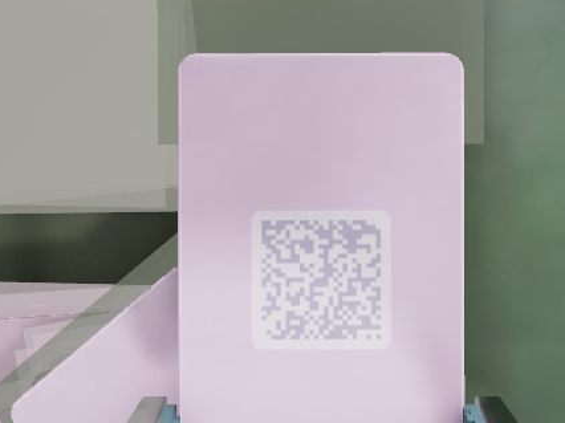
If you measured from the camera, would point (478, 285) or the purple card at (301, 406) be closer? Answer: the purple card at (301, 406)
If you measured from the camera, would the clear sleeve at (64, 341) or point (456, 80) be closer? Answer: point (456, 80)
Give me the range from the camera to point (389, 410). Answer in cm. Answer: 16.1 cm
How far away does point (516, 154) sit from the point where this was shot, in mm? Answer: 220 mm
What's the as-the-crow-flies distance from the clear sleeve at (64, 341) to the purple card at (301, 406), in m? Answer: 0.066 m
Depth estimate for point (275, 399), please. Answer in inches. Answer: 6.4 in
